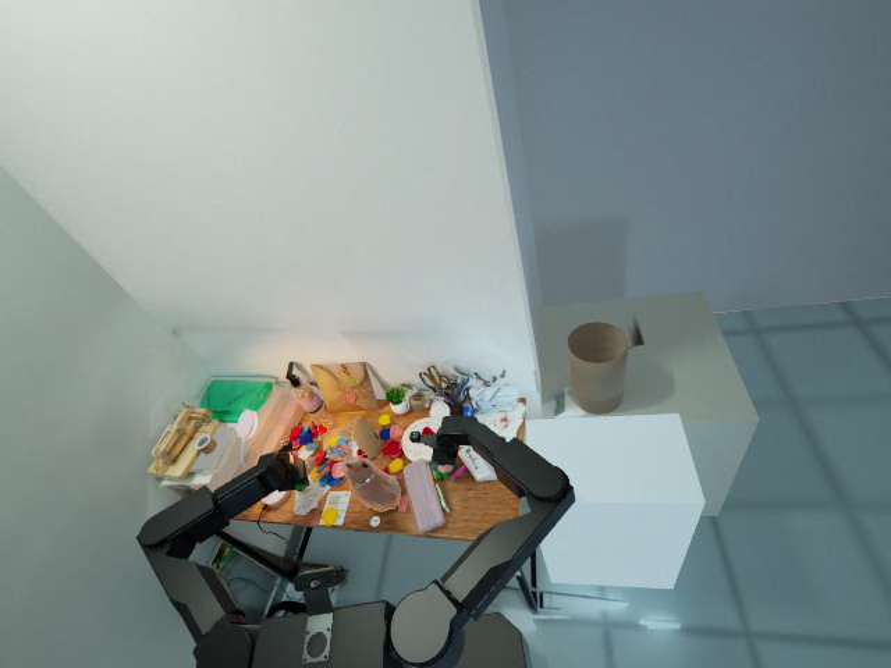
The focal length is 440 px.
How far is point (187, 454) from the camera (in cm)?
136.7
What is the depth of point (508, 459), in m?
0.984
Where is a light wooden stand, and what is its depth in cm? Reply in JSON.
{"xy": [181, 452], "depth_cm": 137.8}
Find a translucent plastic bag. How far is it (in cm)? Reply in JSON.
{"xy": [383, 498], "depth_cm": 121.0}
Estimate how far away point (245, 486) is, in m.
1.125
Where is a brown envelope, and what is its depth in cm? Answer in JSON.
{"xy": [351, 376], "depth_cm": 146.6}
